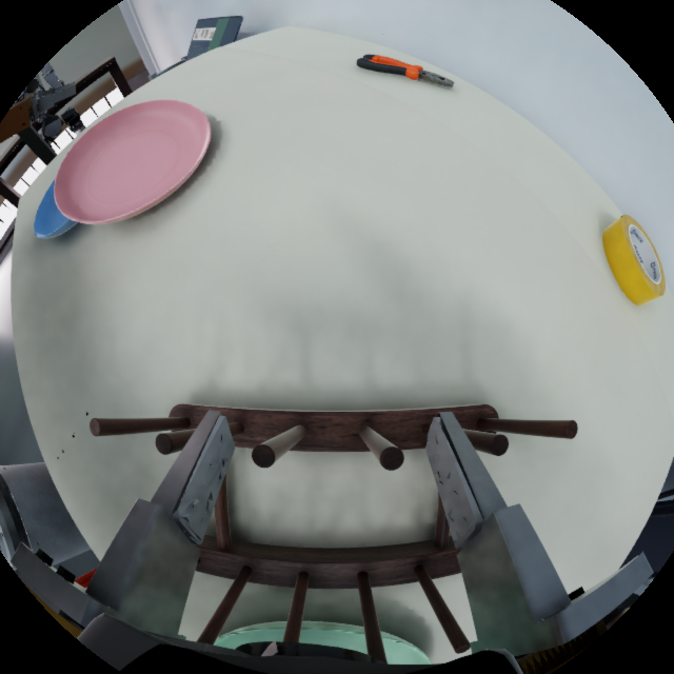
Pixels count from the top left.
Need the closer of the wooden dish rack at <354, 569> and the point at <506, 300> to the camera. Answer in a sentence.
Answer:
Looking at the wooden dish rack at <354, 569> and the point at <506, 300>, the camera sits closer to the wooden dish rack at <354, 569>.
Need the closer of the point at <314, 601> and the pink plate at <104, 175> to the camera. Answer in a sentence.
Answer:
Looking at the point at <314, 601> and the pink plate at <104, 175>, the camera sits closer to the point at <314, 601>.
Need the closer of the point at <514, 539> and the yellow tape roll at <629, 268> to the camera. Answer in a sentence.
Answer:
Looking at the point at <514, 539> and the yellow tape roll at <629, 268>, the camera sits closer to the point at <514, 539>.
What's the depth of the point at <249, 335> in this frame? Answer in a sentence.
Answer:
In this image, the depth of the point at <249, 335> is roughly 184 millimetres.
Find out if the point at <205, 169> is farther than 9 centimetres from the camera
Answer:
yes
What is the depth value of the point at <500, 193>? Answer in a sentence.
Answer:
Along the camera's viewing axis, the point at <500, 193> is 221 millimetres out.
